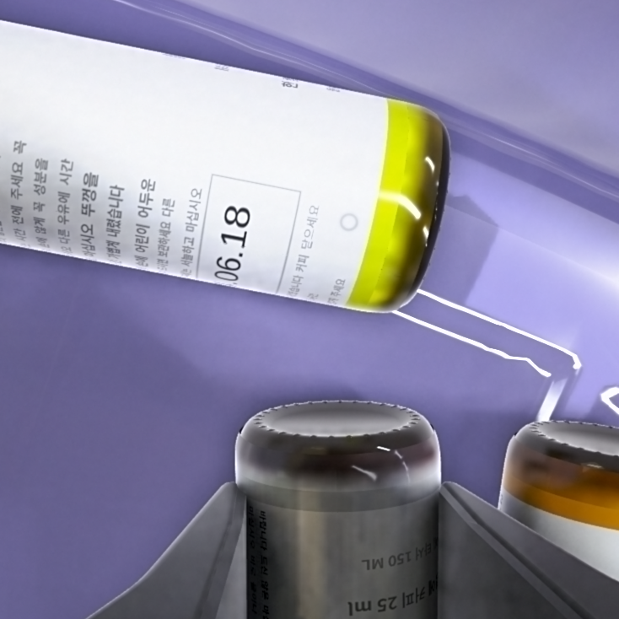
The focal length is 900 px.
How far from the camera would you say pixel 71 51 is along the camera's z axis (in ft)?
0.300

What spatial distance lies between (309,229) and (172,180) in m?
0.015

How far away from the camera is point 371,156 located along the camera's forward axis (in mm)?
91

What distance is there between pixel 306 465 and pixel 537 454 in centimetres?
2.8

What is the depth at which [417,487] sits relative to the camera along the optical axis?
97 millimetres

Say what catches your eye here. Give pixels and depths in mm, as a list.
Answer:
- white bottle [271,176]: 90 mm

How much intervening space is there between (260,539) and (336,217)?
36 millimetres

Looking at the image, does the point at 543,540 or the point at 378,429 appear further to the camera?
the point at 378,429

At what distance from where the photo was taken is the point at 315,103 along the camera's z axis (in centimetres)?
9.3

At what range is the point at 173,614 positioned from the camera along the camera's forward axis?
60 millimetres

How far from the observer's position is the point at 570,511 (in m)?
0.099

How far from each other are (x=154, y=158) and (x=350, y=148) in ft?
0.064

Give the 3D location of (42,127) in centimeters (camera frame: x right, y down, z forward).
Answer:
(-2.6, -1.8, 8.8)

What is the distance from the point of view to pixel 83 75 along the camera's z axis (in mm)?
90

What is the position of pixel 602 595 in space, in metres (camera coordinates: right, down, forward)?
(0.021, 0.021, 0.065)

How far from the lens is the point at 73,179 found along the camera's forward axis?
89 millimetres
